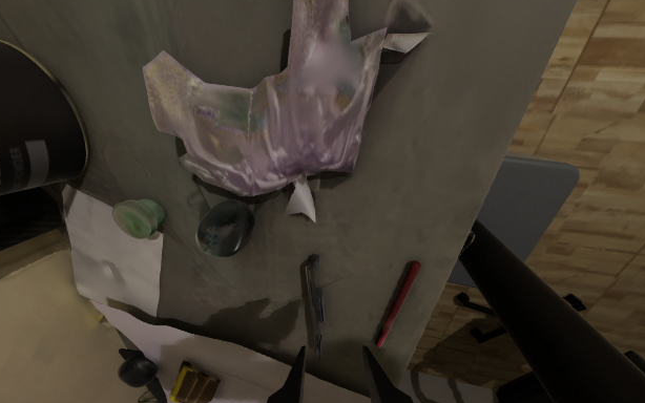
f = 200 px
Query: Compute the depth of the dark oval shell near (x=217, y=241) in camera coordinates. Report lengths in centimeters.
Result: 17.7 cm
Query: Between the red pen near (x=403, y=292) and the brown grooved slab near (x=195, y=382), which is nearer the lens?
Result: The red pen
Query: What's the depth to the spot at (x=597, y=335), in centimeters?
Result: 35.4 cm
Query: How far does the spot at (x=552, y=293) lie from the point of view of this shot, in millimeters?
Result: 435 mm
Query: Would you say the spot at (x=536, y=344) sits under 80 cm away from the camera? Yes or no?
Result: Yes
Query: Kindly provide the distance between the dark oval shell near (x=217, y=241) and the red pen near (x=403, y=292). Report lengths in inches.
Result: 7.2 in
